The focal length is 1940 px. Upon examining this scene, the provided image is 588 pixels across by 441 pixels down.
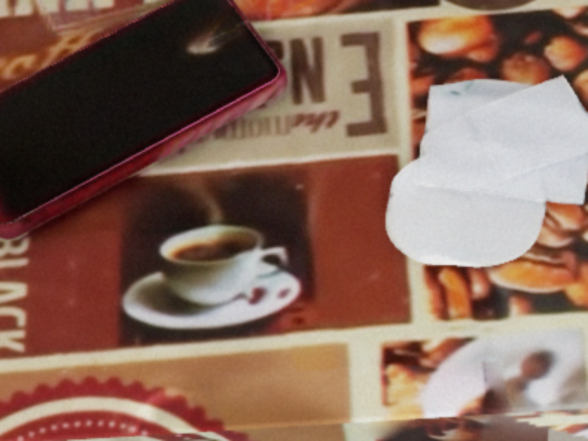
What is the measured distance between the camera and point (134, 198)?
92.3cm

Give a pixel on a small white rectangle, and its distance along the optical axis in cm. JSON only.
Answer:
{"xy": [521, 116], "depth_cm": 92.0}

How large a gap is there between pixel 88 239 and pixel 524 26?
9.36 inches

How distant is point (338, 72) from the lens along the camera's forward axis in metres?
0.951

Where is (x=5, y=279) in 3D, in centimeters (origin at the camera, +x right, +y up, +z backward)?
(-13.5, -2.8, -90.6)

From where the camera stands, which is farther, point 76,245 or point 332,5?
point 332,5

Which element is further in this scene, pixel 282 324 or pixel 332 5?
pixel 332 5

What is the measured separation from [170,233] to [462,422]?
166mm

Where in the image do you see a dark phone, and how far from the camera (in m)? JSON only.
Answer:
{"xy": [139, 116], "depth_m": 0.933}

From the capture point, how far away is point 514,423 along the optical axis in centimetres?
85.8

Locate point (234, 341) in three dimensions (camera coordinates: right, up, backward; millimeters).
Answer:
(-27, -55, -878)

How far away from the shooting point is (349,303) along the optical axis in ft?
2.898

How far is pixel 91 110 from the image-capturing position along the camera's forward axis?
3.074ft

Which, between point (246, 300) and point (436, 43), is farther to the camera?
point (436, 43)

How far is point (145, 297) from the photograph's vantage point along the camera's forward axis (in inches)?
35.22

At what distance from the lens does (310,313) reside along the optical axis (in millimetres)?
882

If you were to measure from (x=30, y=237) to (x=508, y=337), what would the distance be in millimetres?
230

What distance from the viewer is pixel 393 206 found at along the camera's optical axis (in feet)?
2.971

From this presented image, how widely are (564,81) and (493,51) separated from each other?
0.040 m
